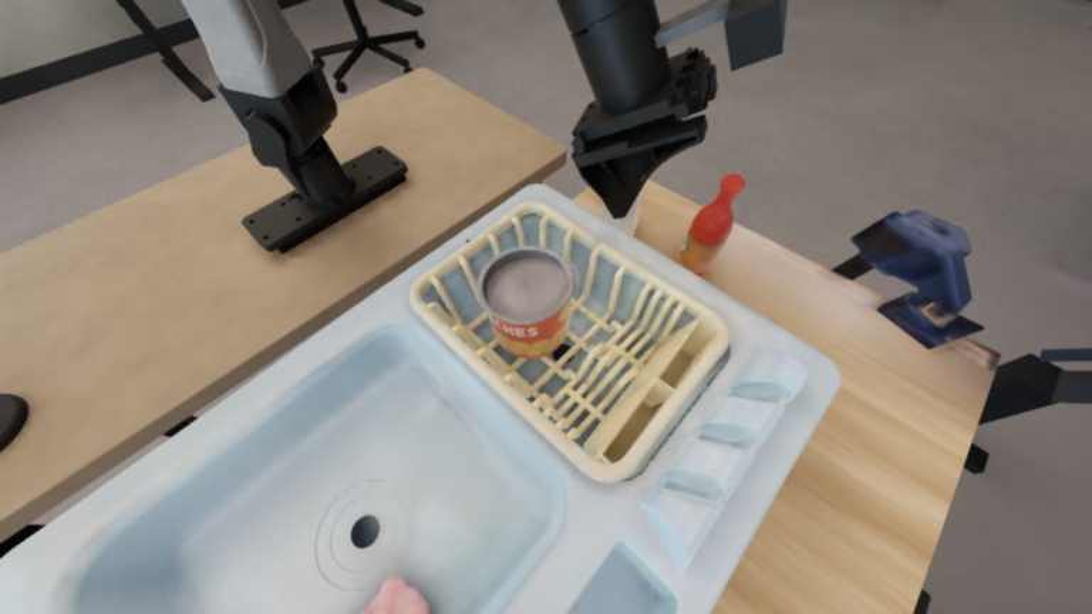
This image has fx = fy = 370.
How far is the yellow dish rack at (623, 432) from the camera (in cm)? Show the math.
Real span ≈ 18.3 cm
Edges: (459, 249), (676, 413)
Apparent span = sqrt((676 - 459)^2 + (413 - 249)^2) = 272 px
Depth = focal length * real span / apparent span = 370 * 18.3 / 272 = 24.9 cm
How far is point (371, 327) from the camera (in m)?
0.247
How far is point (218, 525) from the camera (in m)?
0.235
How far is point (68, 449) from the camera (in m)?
0.322
